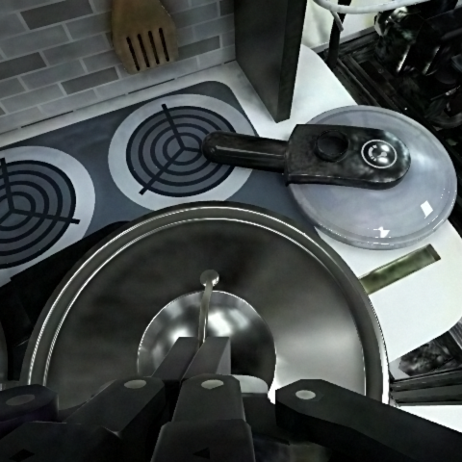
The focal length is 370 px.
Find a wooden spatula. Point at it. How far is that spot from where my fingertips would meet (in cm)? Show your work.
Where the fingertips would meet: pixel (204, 370), depth ≈ 11.6 cm
Wooden spatula: pixel (137, 14), depth ≈ 25.7 cm
Ahead = object depth - fingertip depth = 25.7 - 11.6 = 14.1 cm
Right of the fingertips ≈ -6.6 cm
Down from the fingertips ≈ -19.3 cm
Straight-line distance = √(ahead² + right² + down²) = √(14.1² + (-6.6)² + (-19.3)²) = 24.8 cm
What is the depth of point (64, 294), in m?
0.133
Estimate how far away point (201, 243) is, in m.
0.144
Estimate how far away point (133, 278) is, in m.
0.137
